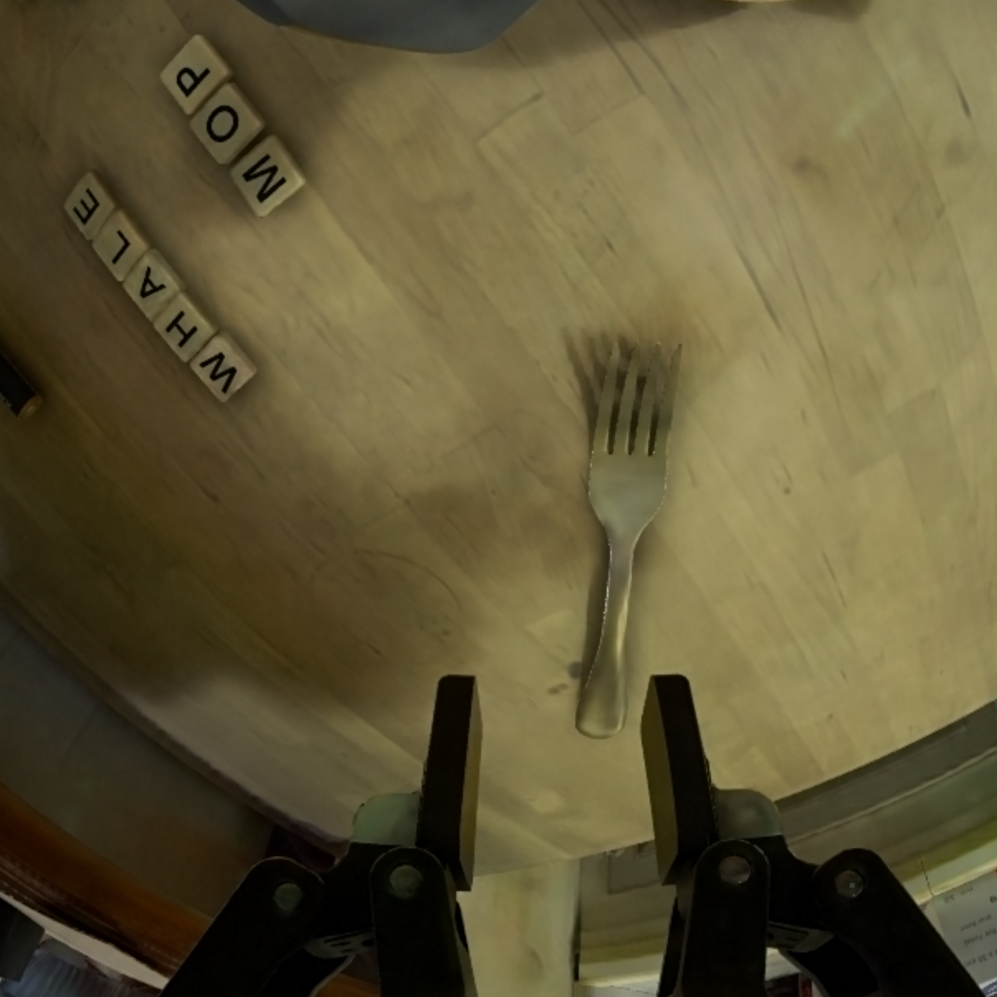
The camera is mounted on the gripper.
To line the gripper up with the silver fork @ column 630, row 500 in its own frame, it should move 0.027 m to the right and 0.017 m down.
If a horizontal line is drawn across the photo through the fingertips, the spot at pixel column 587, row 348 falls above it.
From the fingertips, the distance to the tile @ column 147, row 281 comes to 0.183 m.
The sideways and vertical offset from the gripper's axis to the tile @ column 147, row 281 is 0.137 m to the left and 0.066 m up.
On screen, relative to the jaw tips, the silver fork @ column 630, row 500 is higher.
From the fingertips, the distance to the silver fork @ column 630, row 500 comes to 0.100 m.
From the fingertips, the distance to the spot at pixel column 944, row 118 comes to 0.196 m.
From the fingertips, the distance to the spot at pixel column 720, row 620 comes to 0.144 m.
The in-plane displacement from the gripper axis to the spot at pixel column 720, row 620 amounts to 0.071 m to the right and 0.081 m down.
